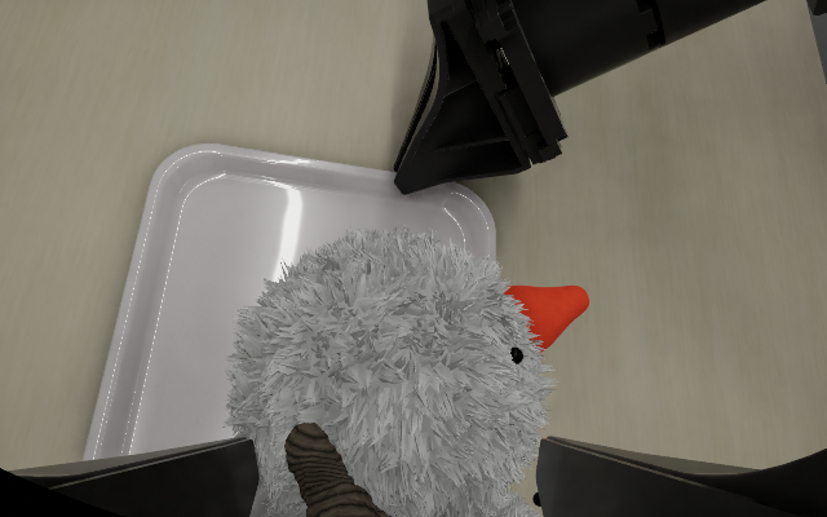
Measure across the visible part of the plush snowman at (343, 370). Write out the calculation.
True span ~ 10.6 cm
Edge pixels: (227, 370), (555, 370)
Span in pixels = 555 - 227 = 328 px
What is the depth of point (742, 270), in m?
0.42
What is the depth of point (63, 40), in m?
0.37
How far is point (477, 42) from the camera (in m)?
0.28
